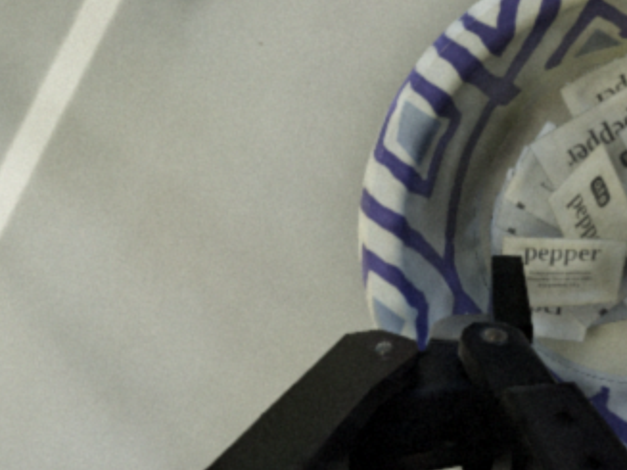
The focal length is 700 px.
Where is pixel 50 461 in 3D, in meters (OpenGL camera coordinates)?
(-0.082, -0.073, -0.264)

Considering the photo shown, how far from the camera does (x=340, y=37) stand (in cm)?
20.5

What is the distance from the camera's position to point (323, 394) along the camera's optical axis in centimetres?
10.5

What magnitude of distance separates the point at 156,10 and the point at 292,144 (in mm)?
56

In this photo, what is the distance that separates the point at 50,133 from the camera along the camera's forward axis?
23.7 centimetres

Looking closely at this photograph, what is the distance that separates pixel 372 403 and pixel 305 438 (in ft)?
0.048

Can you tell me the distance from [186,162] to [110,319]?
0.189 ft

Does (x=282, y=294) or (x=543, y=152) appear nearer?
(x=543, y=152)

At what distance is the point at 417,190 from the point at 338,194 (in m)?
0.043

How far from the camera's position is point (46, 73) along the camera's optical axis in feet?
0.765

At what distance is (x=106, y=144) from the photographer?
23.3cm

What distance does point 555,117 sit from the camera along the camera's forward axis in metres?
0.191

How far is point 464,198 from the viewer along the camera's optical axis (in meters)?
0.197

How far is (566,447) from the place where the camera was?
3.27 inches

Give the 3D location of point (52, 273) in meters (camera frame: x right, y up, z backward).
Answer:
(-0.079, -0.011, -0.248)

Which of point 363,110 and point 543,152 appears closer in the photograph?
point 543,152
